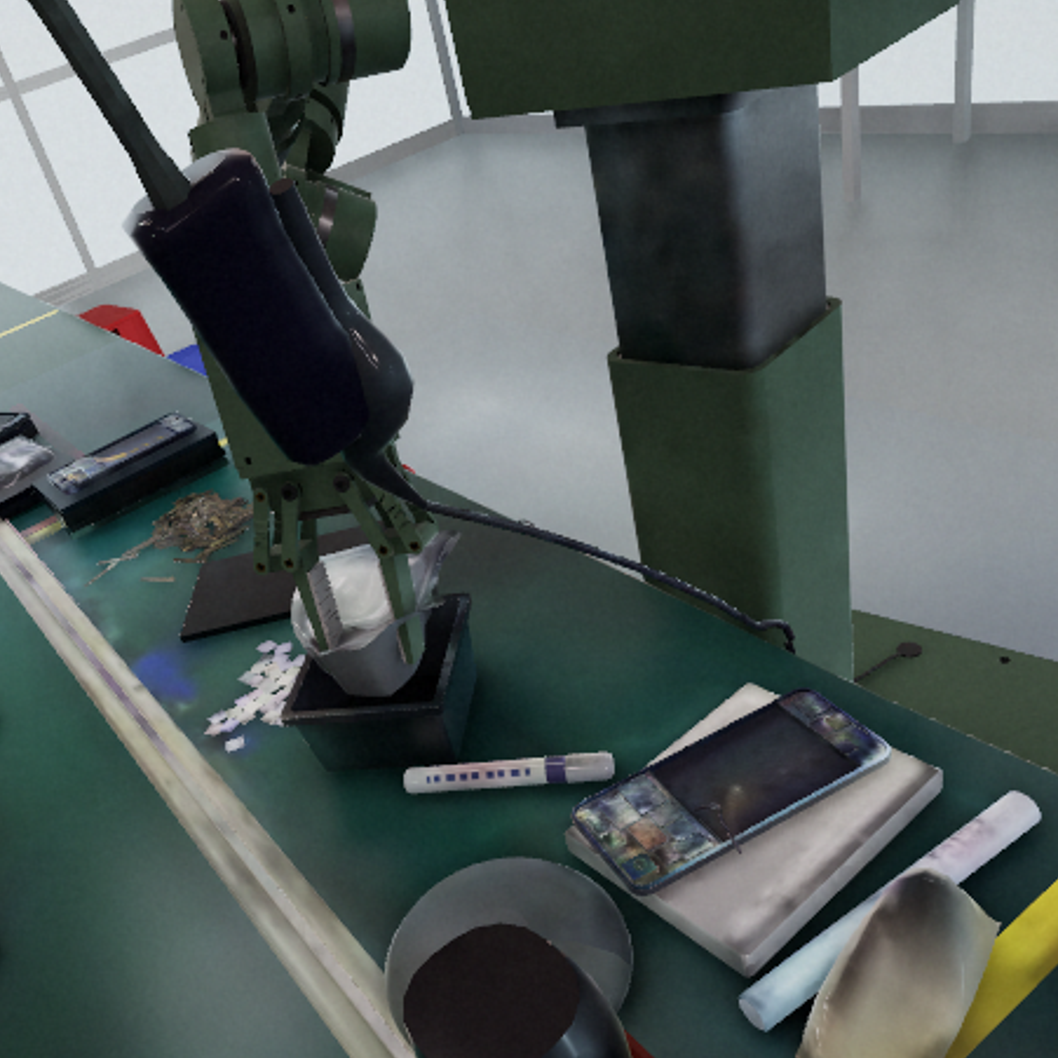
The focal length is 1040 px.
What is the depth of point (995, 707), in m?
1.170
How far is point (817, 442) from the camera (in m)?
0.871
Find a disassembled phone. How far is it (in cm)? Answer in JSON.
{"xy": [815, 744], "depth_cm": 59.2}
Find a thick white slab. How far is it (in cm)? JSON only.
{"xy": [754, 892], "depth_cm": 52.7}
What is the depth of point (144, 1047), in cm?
57.0
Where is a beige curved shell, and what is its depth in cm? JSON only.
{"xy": [939, 937], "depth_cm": 47.6}
